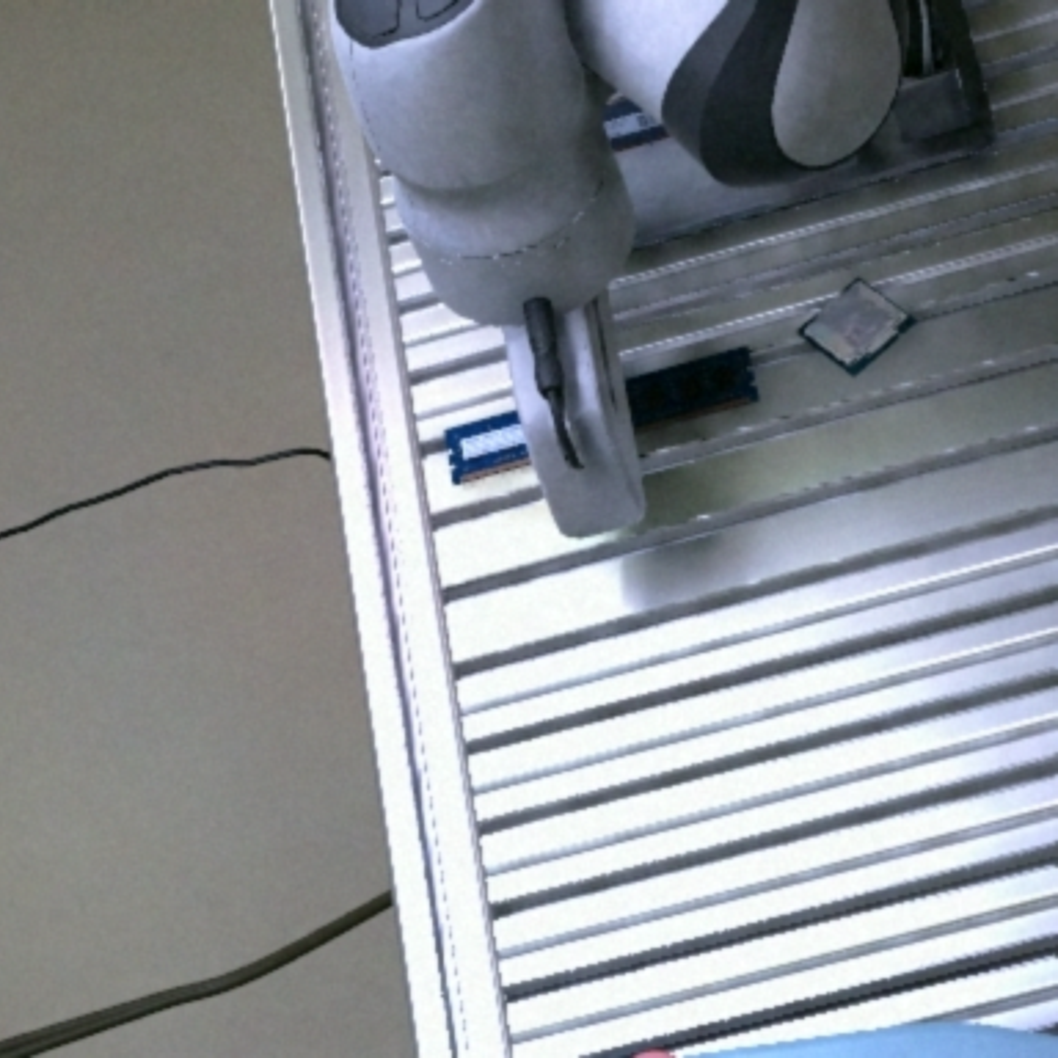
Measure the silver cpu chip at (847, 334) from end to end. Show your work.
Actual span ≈ 3.6 cm
Endpoints: (826, 356), (885, 297)
Span in pixels = √((885 - 826)² + (356 - 297)²) = 83 px
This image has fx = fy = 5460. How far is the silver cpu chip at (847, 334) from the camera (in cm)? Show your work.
Depth = focal length · actual span / span in pixels = 5460 · 3.6 / 83 = 236.8 cm
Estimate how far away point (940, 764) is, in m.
2.139
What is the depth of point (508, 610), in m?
2.245
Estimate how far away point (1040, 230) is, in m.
2.283
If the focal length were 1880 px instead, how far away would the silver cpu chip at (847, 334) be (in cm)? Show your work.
Depth = focal length · actual span / span in pixels = 1880 · 3.6 / 83 = 81.5 cm
